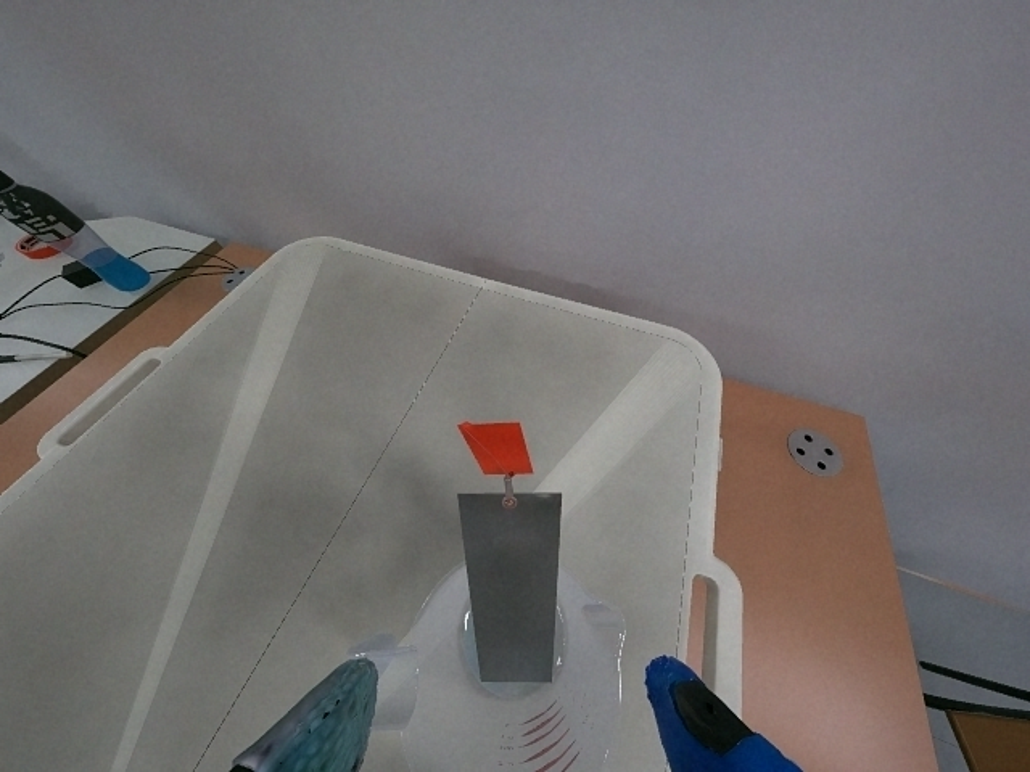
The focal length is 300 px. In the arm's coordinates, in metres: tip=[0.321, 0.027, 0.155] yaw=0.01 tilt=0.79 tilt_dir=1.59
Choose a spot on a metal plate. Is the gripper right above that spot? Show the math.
Metal plate: at (498, 534)
Where the gripper would land: (514, 603)
Gap right in the image ≈ -0.008 m
Gap up in the image ≈ 0.030 m
Image right, in the arm's axes = (cos(yaw), sin(yaw)) = (cos(0.01), sin(0.01)) = (1.000, 0.010)
Image up, in the arm's axes = (-sin(yaw), cos(yaw)) = (-0.010, 1.000)
Move = gap right × image right + gap up × image up = -0.008 × (1.000, 0.010) + 0.030 × (-0.010, 1.000) = (-0.008, 0.030) m
New position = tip + move = (0.321, 0.027) + (-0.008, 0.030) = (0.313, 0.057) m
Distance to move = √((-0.008)² + 0.030²) = 0.031 m
Lined up (within 0.02 m)? 0.031 ≥ 0.02, so no
